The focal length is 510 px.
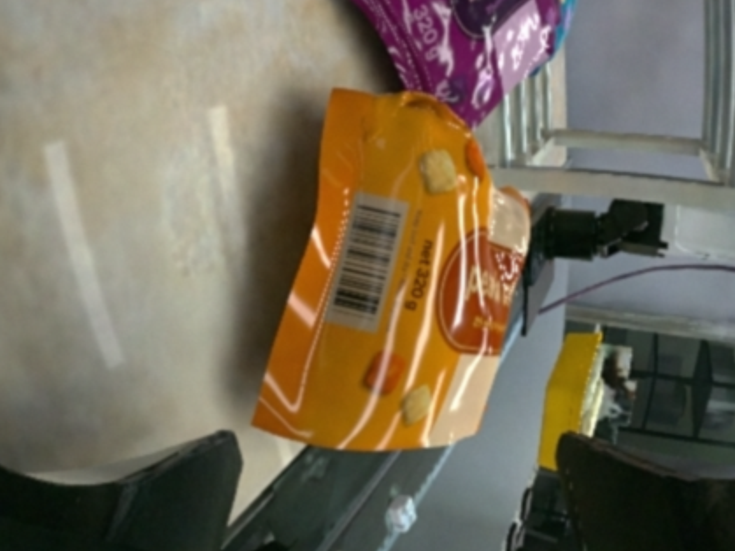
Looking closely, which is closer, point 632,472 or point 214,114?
point 632,472

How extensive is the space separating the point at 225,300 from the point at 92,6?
0.331 feet

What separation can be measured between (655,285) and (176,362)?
90.9 cm

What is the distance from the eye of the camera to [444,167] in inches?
6.87

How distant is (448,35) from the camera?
21.2 cm

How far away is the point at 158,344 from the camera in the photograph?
0.142m

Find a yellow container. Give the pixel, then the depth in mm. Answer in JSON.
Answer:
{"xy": [574, 351], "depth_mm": 901}

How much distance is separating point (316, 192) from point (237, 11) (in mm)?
79

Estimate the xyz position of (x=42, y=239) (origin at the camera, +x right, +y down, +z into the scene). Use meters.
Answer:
(-0.079, -0.009, 0.106)

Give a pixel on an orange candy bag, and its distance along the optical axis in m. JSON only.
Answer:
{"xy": [428, 274], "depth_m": 0.176}

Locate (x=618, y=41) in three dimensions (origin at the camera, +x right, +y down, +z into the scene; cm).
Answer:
(41.5, -39.9, 72.2)

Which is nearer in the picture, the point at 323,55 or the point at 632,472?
the point at 632,472

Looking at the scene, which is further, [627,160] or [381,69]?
[627,160]

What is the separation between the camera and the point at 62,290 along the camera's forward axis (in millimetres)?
112

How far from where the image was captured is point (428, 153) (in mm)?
171

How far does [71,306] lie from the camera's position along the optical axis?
0.376 ft

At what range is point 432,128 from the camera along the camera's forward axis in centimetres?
17.2

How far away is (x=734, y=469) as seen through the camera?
0.216ft

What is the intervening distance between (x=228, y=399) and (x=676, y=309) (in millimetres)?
911
